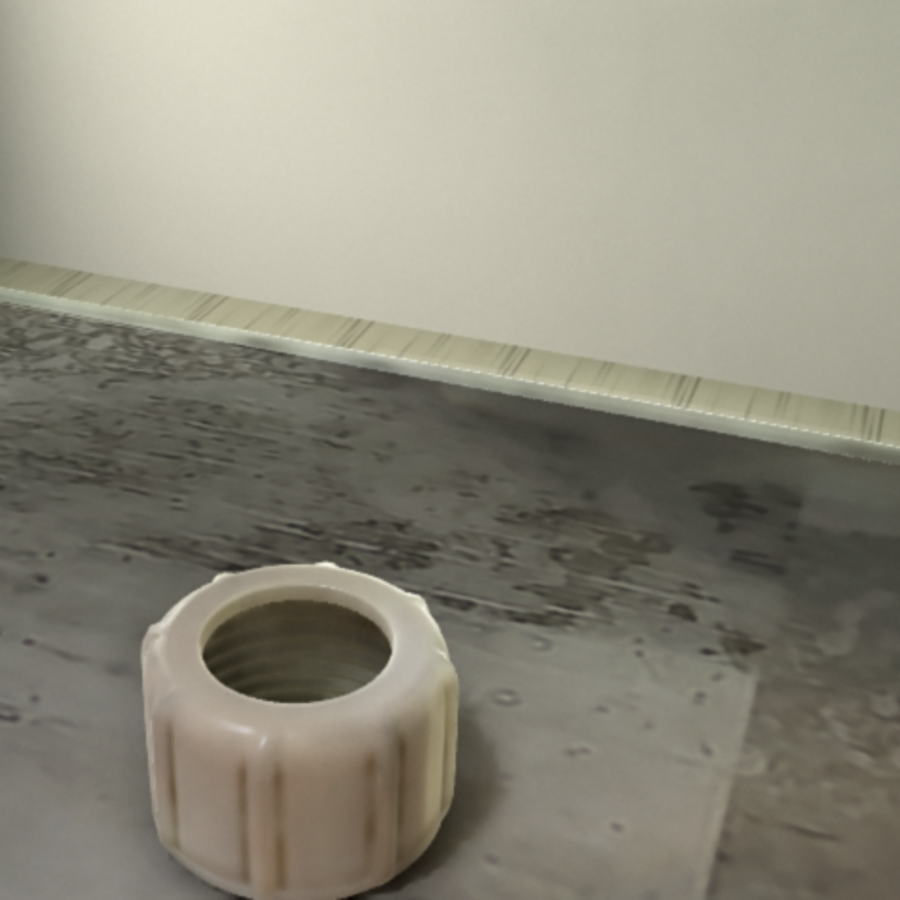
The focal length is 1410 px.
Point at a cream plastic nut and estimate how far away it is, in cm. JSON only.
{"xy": [289, 771], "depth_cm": 15.6}
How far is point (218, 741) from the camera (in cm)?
15.7
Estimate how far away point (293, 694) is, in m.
0.196
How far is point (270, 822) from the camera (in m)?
0.159
